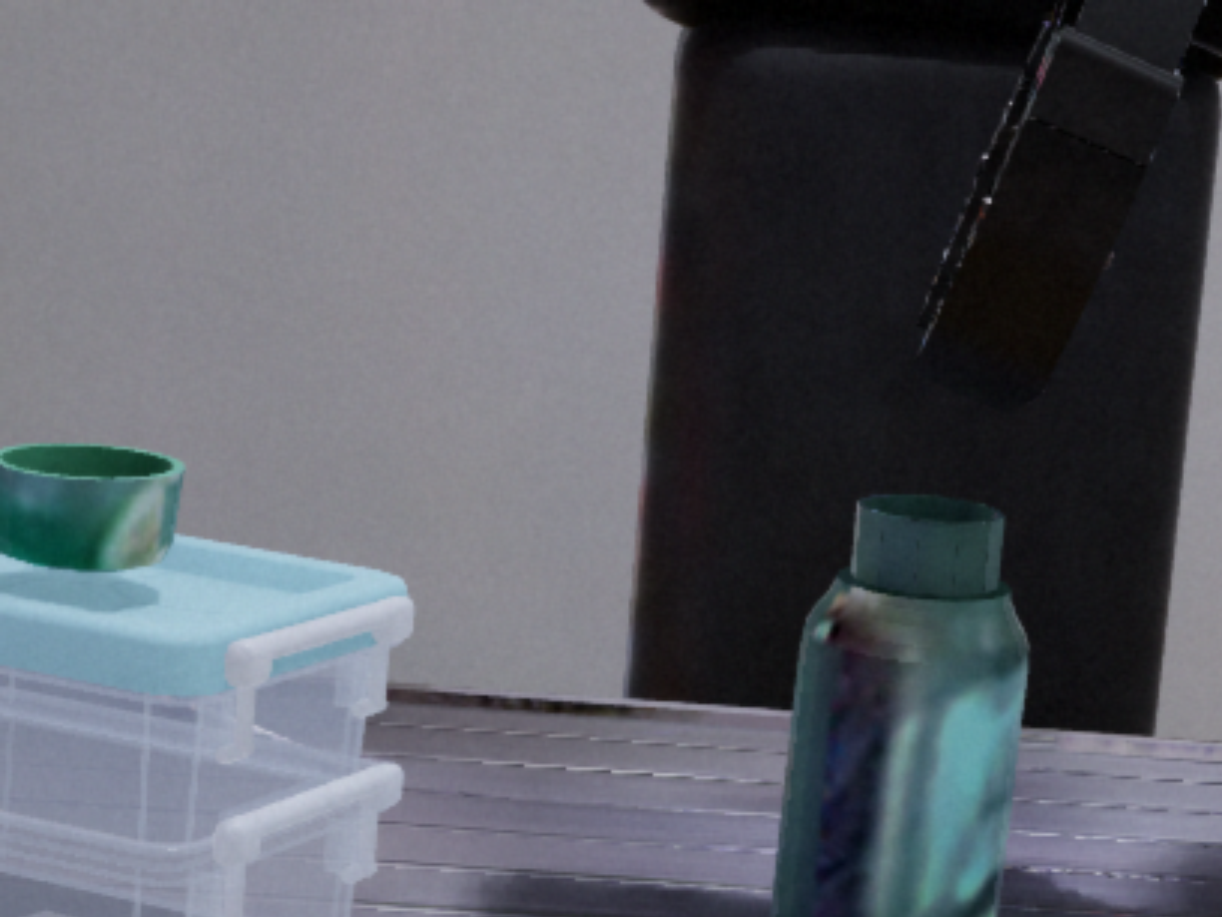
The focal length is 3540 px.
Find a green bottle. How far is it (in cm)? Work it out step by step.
Position in the image: (938, 603)
Endpoints: (790, 718), (1018, 745)
Size in the image = sqrt((1018 - 790)^2 + (745 - 718)^2) = 230 px
True size: about 5.3 cm
Depth = focal length * true size / size in the image = 3540 * 5.3 / 230 = 81.6 cm
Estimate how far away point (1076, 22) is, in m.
0.73
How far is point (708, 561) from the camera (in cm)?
115.4
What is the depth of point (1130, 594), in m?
1.17
